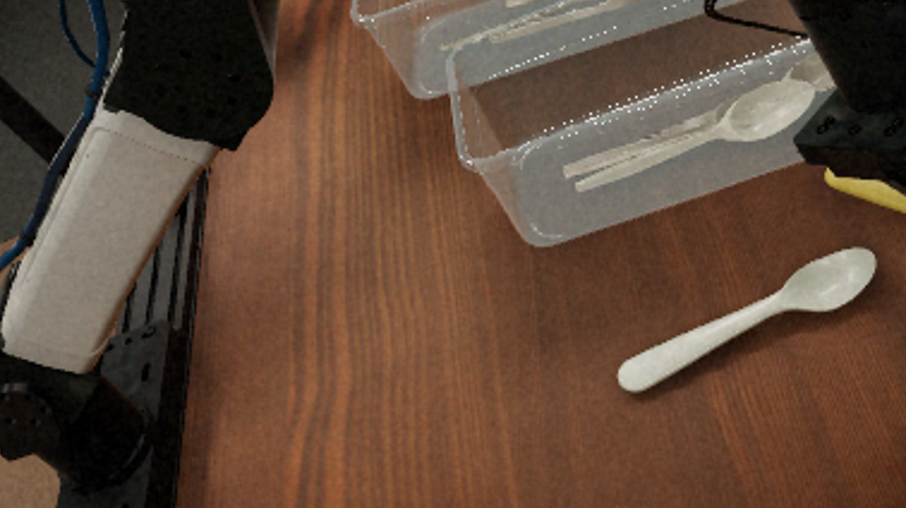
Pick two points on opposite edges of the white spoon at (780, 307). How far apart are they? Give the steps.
Real size ≈ 15.8 cm
Endpoints: (623, 386), (877, 259)
Apparent size = √((877 − 623)² + (386 − 259)²) = 284 px
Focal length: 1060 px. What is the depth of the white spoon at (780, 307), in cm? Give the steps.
Depth = focal length × real size / apparent size = 1060 × 15.8 / 284 = 59.0 cm
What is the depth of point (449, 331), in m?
0.70
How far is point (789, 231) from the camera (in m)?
0.64
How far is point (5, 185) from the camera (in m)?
2.58
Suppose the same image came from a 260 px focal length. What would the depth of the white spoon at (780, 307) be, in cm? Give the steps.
Depth = focal length × real size / apparent size = 260 × 15.8 / 284 = 14.5 cm
